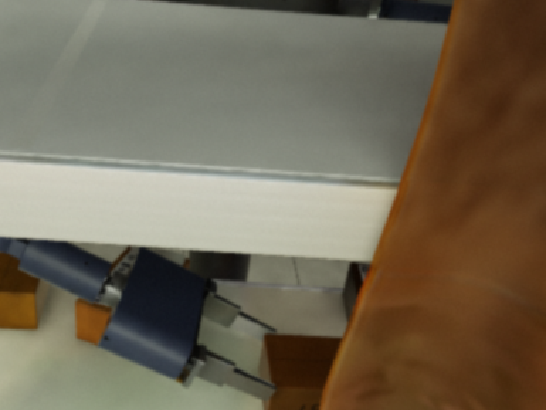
Comparing the surface at <307, 117> and the surface at <298, 365>, the more distant object is the surface at <298, 365>.
The surface at <542, 223> has a depth from the camera of 368 mm.
Seen from the camera, the surface at <254, 335> lies at a depth of 725 mm.
Seen from the camera, the surface at <126, 278> lies at a depth of 643 mm.
The scene depth at the surface at <0, 341> is 715 mm.
